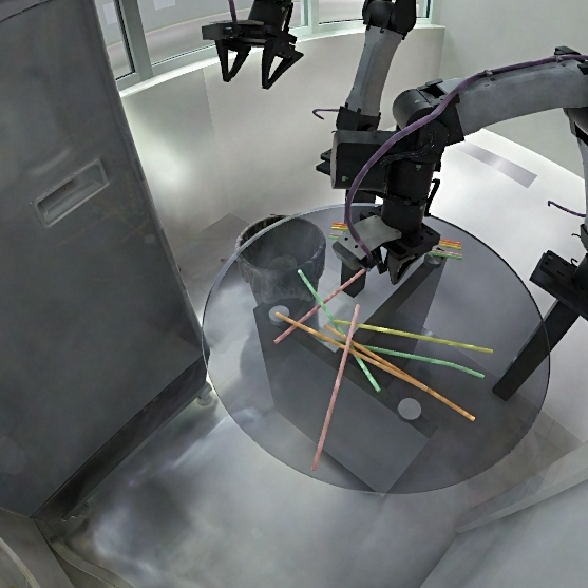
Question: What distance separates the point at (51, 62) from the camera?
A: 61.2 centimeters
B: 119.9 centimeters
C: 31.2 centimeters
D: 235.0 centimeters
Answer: C

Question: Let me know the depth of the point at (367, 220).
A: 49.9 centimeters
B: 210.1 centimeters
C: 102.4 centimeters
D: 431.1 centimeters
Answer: A

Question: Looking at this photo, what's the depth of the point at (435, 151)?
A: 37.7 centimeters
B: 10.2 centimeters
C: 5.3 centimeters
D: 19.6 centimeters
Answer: A

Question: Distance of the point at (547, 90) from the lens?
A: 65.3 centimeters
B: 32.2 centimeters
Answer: B

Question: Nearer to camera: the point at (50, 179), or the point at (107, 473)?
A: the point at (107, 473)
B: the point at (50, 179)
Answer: B

